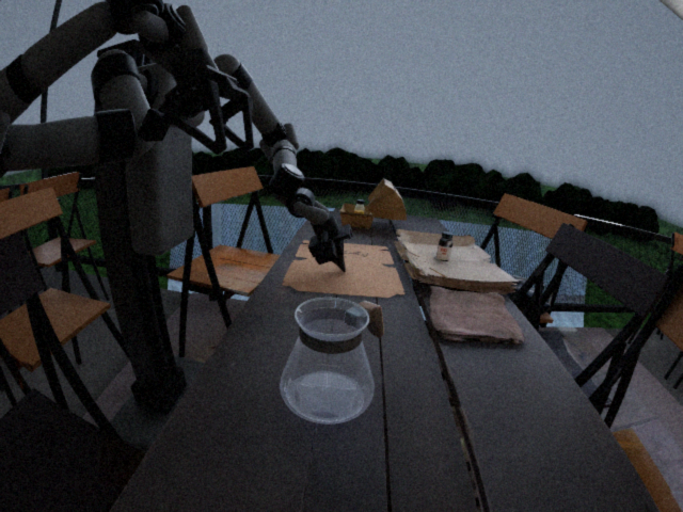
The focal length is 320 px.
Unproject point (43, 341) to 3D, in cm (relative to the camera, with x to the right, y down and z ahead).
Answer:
(-60.9, 17.5, 42.3)

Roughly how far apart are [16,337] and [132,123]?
927 mm

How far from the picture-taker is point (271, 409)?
351 millimetres

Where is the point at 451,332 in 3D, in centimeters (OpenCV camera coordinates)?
(19.1, 13.2, 51.3)

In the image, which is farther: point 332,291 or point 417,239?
point 417,239

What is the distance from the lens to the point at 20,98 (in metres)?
0.193

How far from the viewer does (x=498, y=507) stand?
0.220 m

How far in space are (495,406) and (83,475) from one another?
2.414ft

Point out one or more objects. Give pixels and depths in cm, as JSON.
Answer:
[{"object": "cardboard box blank", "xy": [371, 282], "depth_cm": 73.3}, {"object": "chair", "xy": [75, 312], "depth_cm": 84.4}, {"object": "glass jug", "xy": [311, 377], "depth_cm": 32.3}]

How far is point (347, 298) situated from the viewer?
2.139 ft

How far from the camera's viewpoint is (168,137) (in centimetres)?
56.3

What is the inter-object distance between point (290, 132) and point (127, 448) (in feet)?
2.913

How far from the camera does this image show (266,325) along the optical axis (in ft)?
1.732

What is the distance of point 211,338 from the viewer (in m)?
1.516

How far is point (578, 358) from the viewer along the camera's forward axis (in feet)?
4.770

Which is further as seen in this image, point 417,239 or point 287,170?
point 417,239

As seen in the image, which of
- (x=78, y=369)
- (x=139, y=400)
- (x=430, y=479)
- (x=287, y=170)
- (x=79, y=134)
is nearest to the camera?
(x=430, y=479)

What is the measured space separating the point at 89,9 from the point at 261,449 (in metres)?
0.530
